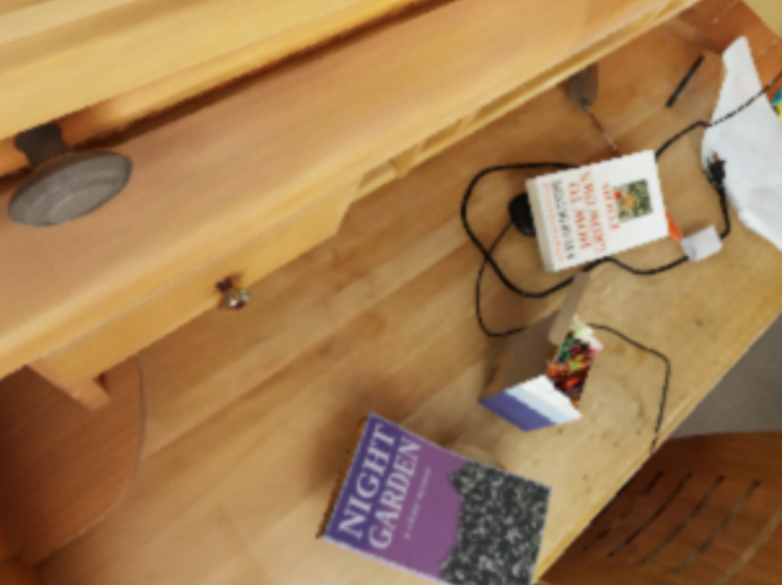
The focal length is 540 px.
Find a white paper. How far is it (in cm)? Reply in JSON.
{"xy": [775, 166], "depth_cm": 76.9}
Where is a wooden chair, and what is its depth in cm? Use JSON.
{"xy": [690, 555], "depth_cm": 62.1}
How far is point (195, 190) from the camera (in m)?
0.152
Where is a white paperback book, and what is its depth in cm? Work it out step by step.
Location: (576, 210)
Endpoints: (587, 165), (608, 253)
Size in the image = √((608 − 587)² + (253 − 165)²) = 90 px
Physical size ≈ 10.3 cm
Distance from the camera = focal length × physical size / size in the image = 540 × 10.3 / 90 = 61.8 cm
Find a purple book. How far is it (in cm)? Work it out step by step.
Location: (418, 534)
Endpoints: (339, 473), (538, 552)
Size in the image = √((538 − 339)² + (552 − 473)²) = 214 px
Physical size ≈ 17.4 cm
Distance from the camera = focal length × physical size / size in the image = 540 × 17.4 / 214 = 43.9 cm
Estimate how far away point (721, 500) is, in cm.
68.3
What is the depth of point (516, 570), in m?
0.431
